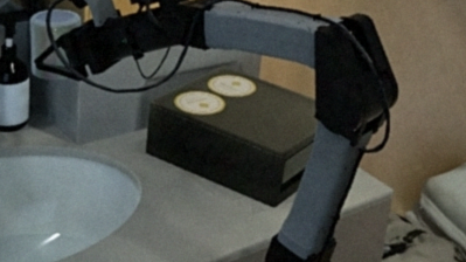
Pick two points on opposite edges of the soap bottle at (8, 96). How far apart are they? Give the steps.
True size ≈ 15.3 cm
Endpoints: (8, 38), (8, 132)
Size in pixels = 132 − 38 = 94 px
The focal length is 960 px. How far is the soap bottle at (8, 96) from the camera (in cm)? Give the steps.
Depth = focal length × true size ÷ size in pixels = 960 × 15.3 ÷ 94 = 156.3 cm
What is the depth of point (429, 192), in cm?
217.7
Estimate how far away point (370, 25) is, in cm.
116.3
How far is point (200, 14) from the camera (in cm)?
121.5
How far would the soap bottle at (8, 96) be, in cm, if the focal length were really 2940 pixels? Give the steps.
Depth = focal length × true size ÷ size in pixels = 2940 × 15.3 ÷ 94 = 478.5 cm
